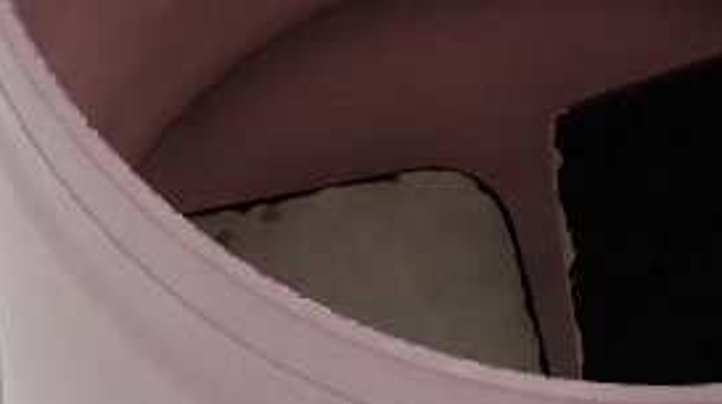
Tell me how far into the scene the spot at pixel (371, 104) sits, measured from the camera. Answer in centimeters.
about 54.9cm
What depth does the camera see the spot at pixel (710, 130) at, in centimeters?
about 50.2cm
The spot at pixel (9, 215) closer than 70cm to the lens? Answer yes or no.
yes
Less than 40cm between the lens and the spot at pixel (585, 225)? Answer yes or no.
no
Between the spot at pixel (585, 225) and the spot at pixel (588, 80), what's the distance, in centimeters?
about 4.7cm
Can you tell how far the spot at pixel (226, 114) is from the camera, in centimeters?
about 54.9cm
